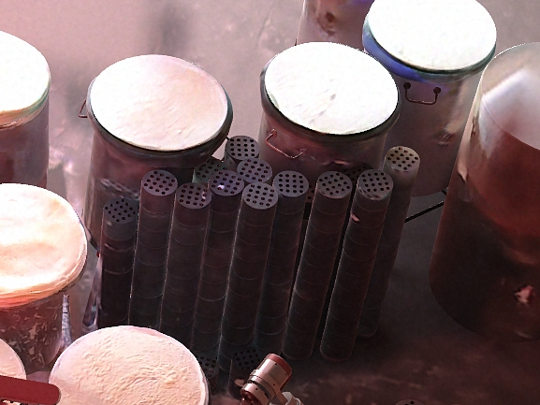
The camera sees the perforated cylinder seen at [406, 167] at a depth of 498 cm.
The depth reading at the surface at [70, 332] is 481 cm.
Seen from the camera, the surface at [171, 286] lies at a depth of 505 cm.
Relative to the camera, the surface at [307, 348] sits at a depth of 538 cm.
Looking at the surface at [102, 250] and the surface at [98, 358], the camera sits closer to the surface at [98, 358].
